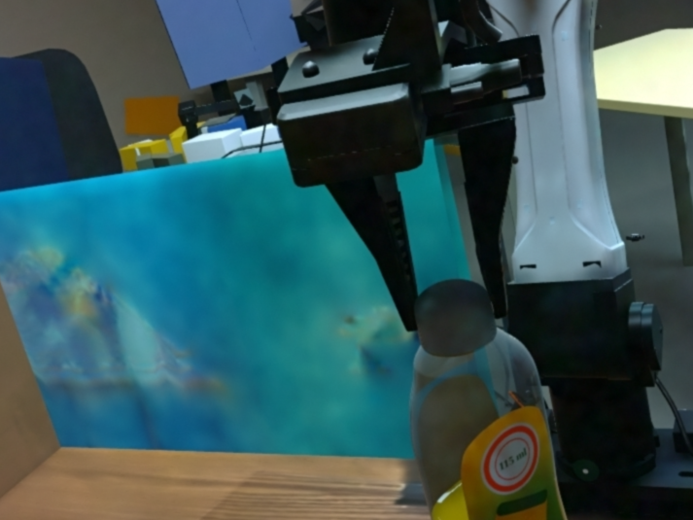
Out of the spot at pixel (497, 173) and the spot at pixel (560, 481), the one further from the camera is the spot at pixel (560, 481).
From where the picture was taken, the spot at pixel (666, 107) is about 176.6 cm away.
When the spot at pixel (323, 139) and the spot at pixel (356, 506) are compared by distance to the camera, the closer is the spot at pixel (323, 139).
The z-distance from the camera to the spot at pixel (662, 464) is 60.2 cm.
